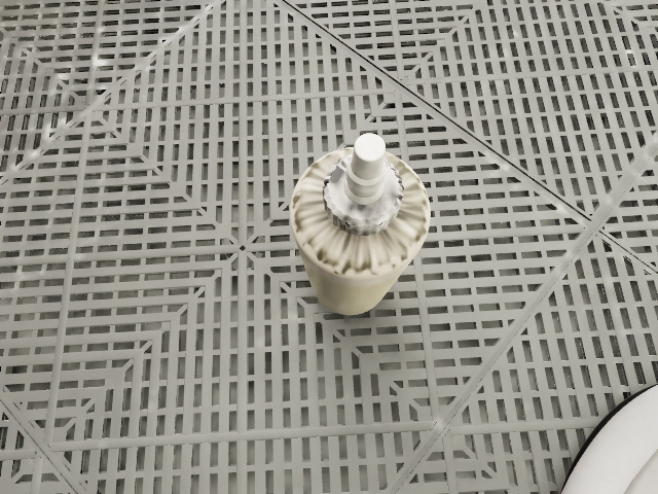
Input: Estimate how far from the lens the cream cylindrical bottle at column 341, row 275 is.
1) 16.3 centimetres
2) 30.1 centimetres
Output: 1
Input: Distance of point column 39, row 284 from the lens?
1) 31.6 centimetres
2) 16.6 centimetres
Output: 1
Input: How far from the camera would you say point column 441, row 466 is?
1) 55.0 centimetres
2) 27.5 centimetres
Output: 2
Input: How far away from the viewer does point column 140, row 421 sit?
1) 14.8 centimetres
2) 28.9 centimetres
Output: 2
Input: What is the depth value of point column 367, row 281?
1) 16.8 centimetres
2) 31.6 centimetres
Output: 1
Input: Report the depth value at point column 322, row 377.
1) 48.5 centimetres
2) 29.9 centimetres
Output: 2
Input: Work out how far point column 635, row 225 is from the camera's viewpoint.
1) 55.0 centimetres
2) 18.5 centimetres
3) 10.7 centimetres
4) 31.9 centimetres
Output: 4
